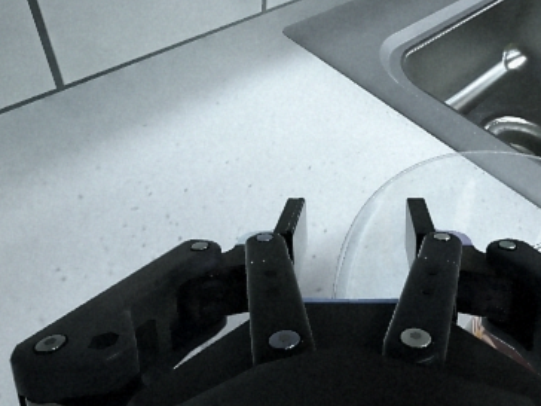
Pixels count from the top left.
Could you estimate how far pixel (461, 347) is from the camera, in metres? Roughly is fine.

around 0.10m

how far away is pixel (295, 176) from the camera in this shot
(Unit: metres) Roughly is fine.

around 0.35m

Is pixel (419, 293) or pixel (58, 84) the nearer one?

pixel (419, 293)

